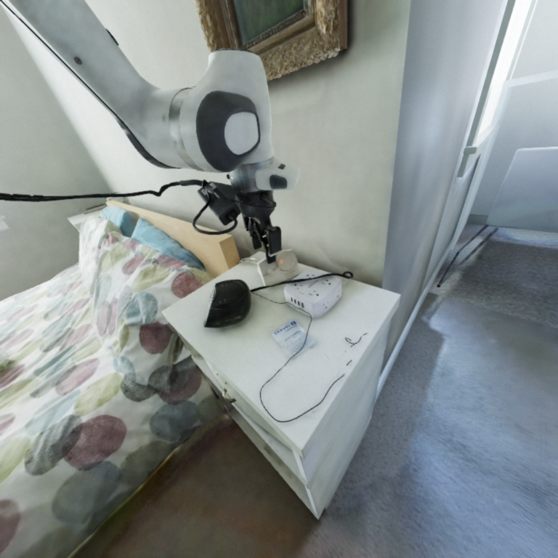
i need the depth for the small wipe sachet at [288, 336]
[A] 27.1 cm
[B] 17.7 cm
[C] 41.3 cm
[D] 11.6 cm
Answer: C
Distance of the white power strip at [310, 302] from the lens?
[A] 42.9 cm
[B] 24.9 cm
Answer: A
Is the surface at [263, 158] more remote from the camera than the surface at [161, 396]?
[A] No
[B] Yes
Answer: A
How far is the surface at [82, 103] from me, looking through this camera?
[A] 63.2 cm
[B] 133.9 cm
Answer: B
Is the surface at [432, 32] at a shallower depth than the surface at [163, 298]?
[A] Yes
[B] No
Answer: A
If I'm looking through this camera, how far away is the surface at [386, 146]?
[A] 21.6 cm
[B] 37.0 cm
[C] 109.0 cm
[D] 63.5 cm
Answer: B
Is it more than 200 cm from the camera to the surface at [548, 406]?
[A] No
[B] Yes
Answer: A
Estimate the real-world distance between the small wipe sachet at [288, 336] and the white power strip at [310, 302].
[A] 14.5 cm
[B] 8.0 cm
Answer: B
